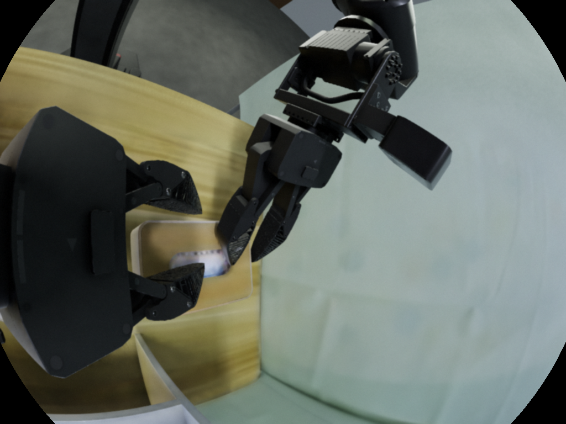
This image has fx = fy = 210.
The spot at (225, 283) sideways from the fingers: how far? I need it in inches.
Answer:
0.3 inches right.
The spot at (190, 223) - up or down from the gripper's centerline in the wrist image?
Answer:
Up.
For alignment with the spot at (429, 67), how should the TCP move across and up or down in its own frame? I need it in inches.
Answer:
12.9 inches right, 10.9 inches up.
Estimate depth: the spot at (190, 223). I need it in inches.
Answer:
~8.5 inches.
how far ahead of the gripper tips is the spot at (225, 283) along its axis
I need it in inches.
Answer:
~1.9 inches.
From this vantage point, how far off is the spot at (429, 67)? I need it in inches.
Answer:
~9.7 inches.
